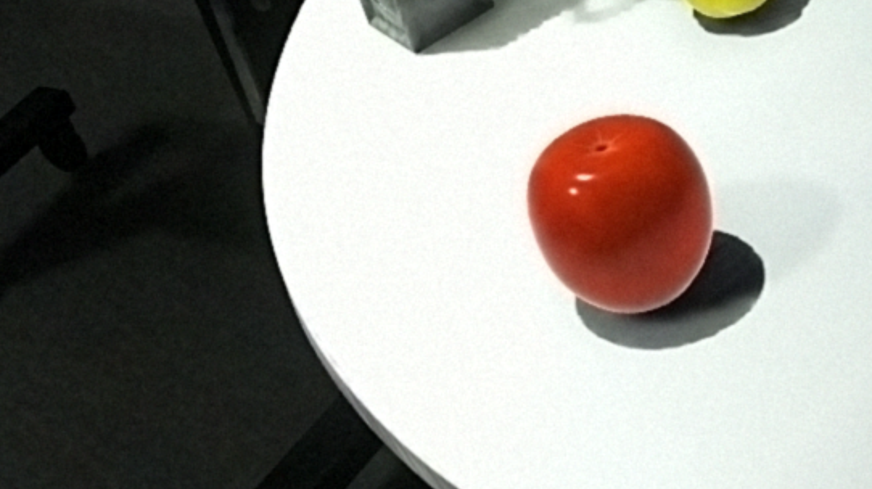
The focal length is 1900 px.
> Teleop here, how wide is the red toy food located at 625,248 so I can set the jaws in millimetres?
75 millimetres
